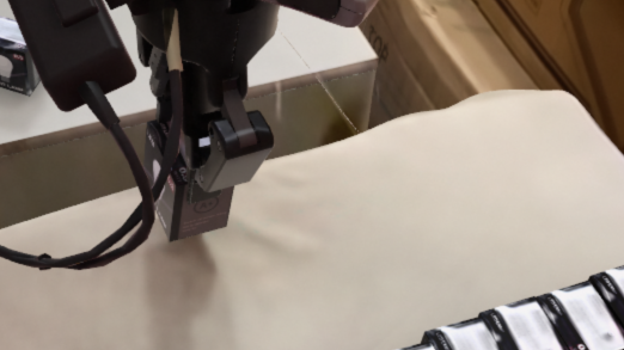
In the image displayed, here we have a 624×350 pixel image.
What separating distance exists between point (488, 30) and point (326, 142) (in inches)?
9.66

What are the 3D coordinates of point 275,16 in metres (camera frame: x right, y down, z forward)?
(-0.018, -0.078, 0.528)

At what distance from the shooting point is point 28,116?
3.414ft

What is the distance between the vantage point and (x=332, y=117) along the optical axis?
1191mm

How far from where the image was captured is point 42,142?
1.037 m

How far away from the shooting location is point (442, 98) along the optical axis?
123.4 centimetres

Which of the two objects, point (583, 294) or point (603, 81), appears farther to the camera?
point (603, 81)

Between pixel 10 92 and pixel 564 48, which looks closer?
pixel 10 92

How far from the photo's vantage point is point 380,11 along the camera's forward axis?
4.495ft

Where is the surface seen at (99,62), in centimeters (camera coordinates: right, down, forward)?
(-8.7, -4.6, 44.0)

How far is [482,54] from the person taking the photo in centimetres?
122.8

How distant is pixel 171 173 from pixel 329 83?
0.552 meters

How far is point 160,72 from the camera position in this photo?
0.589 meters

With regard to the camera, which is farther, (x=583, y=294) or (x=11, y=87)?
(x=11, y=87)

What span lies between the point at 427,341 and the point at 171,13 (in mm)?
246

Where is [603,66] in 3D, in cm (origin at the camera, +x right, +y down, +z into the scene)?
(29.8, -11.1, 110.4)

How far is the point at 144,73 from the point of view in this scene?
3.598 ft

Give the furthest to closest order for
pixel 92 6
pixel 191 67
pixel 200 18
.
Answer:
pixel 191 67 → pixel 200 18 → pixel 92 6

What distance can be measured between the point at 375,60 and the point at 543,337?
57.9cm

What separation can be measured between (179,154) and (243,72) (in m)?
0.106

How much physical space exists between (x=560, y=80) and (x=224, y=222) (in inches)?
24.34

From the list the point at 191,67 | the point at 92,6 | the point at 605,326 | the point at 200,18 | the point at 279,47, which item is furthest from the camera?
the point at 279,47

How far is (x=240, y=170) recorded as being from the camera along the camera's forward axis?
557mm
